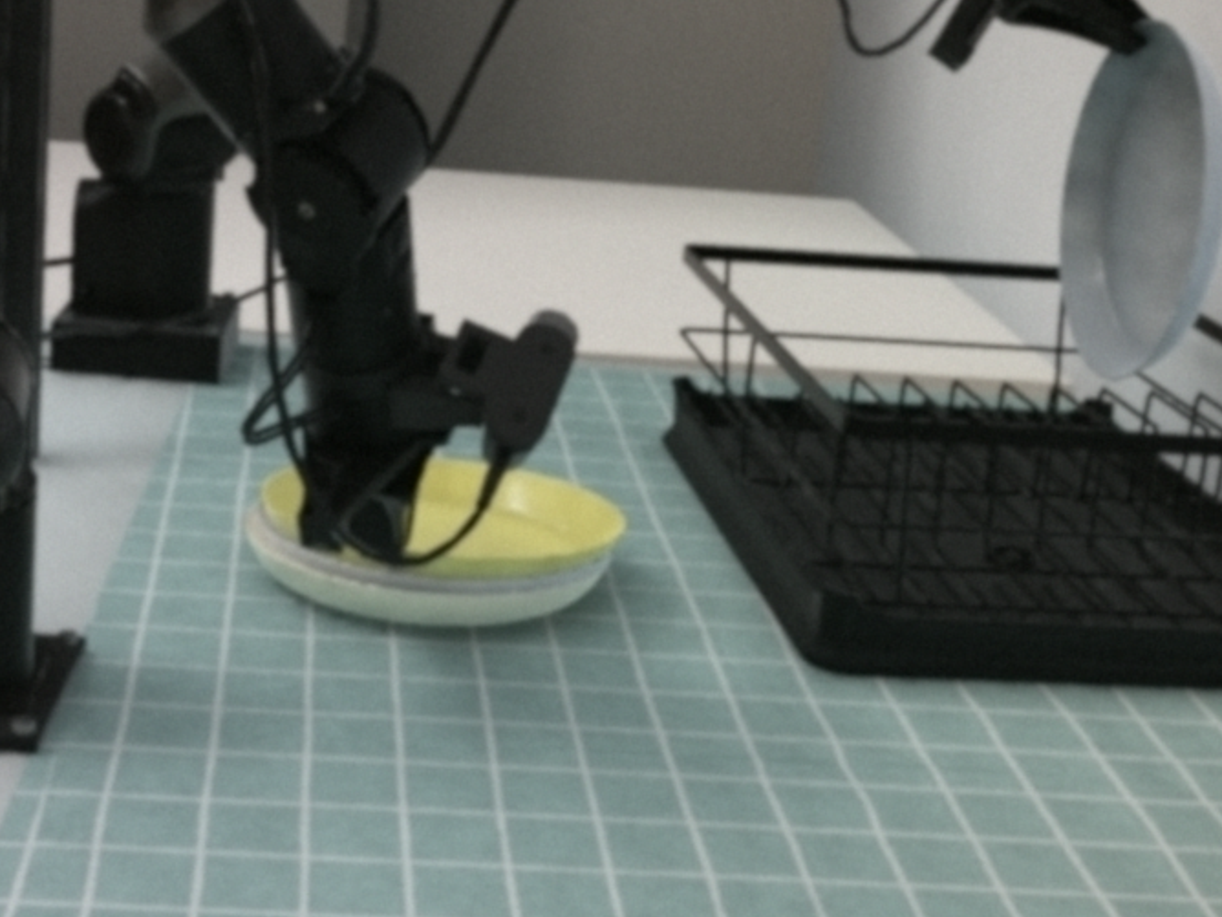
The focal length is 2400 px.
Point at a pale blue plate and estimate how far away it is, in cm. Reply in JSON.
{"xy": [1120, 211], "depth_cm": 132.3}
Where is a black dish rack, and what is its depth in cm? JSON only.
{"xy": [1069, 438], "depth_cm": 115.2}
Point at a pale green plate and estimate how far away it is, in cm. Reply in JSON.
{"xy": [357, 595], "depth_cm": 116.6}
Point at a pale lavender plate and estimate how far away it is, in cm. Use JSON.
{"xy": [346, 571], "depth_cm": 116.9}
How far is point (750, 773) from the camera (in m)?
1.046
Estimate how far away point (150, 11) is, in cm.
95.2
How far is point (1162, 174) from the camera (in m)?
1.270
